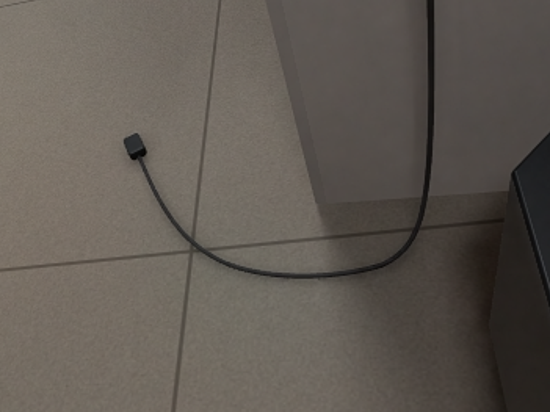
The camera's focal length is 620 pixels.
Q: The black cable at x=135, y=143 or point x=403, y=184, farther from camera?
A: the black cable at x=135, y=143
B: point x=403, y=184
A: A
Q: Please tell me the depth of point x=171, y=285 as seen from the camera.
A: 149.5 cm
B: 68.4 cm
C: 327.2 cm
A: B
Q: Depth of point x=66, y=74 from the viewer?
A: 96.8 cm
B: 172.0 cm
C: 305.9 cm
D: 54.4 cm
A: A
